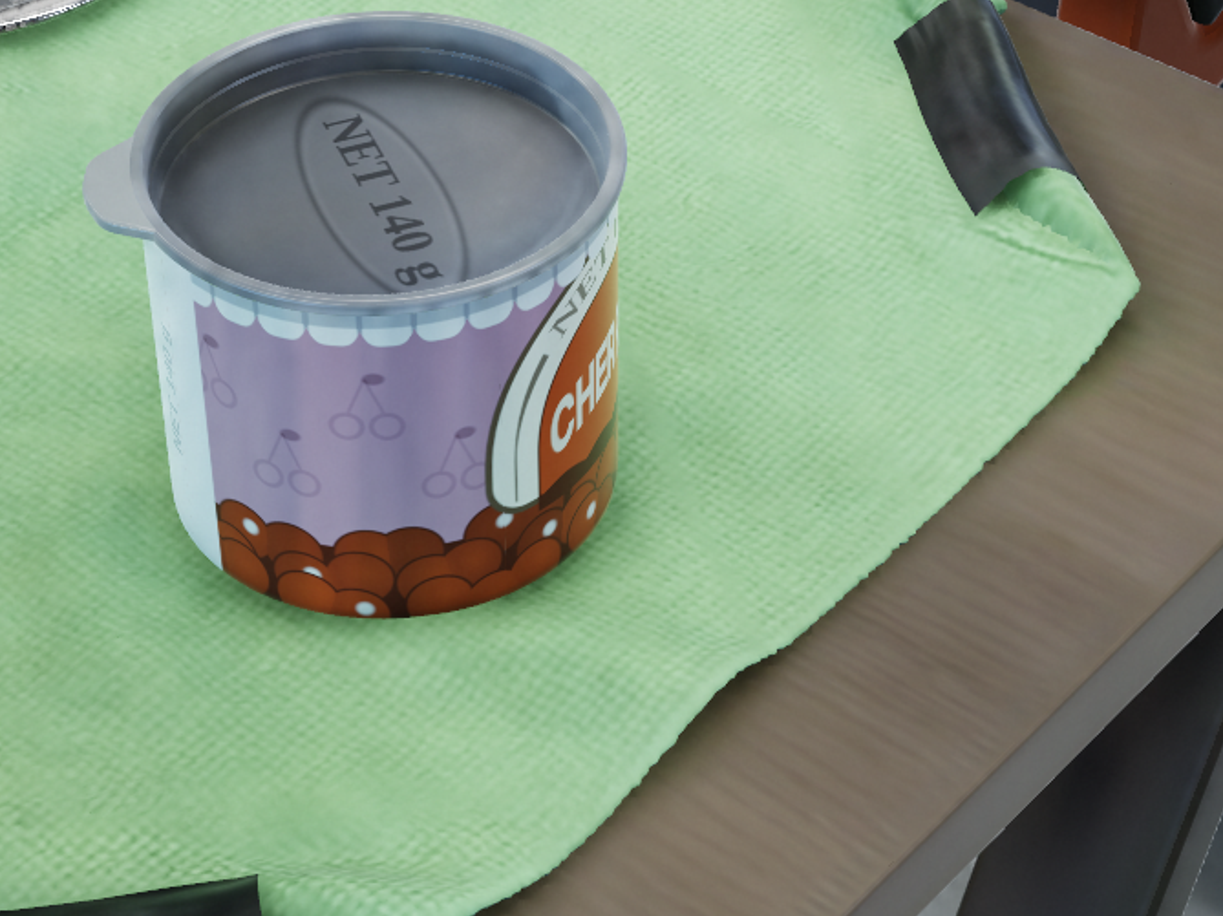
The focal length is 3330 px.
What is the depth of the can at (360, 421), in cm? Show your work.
True size ~ 6.1 cm
Opposite edges: (166, 437), (617, 401)
Size in pixels = sqrt((617 - 166)**2 + (437 - 401)**2) = 452 px
Distance from the camera = focal length * true size / size in pixels = 3330 * 6.1 / 452 = 44.9 cm
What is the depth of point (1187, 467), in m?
0.477
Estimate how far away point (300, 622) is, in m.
0.453
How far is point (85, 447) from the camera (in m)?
0.482
